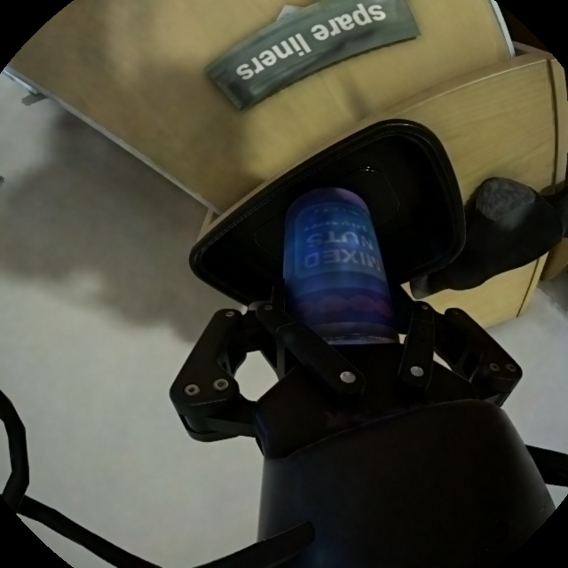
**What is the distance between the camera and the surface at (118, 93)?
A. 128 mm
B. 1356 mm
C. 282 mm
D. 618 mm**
A.

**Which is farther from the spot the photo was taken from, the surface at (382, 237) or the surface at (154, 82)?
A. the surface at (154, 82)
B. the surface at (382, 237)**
B.

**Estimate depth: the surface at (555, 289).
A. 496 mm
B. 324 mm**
B.

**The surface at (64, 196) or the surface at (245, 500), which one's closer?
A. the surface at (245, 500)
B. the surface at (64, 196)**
B.

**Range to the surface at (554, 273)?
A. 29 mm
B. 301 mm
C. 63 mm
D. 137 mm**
B.

